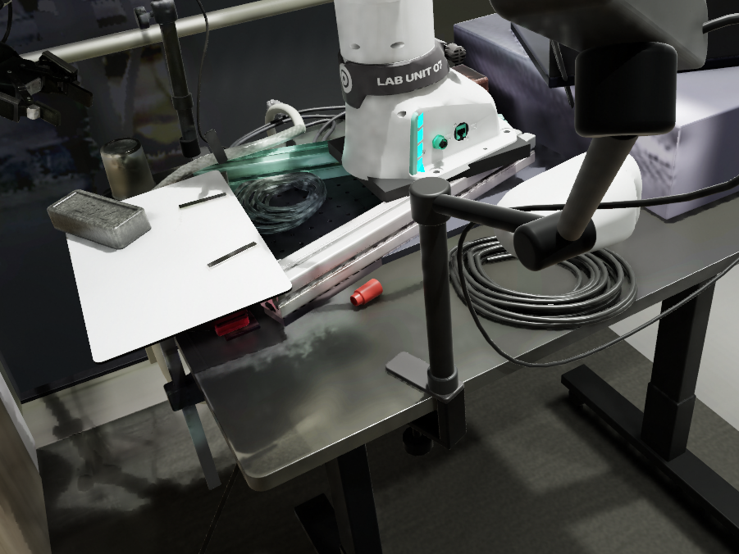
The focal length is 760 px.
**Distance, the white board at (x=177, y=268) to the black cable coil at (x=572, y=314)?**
0.413 metres

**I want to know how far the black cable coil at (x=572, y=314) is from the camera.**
0.755 metres

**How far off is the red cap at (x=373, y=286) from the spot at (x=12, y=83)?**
0.582 metres

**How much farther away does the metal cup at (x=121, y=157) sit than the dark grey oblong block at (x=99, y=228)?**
0.181 metres

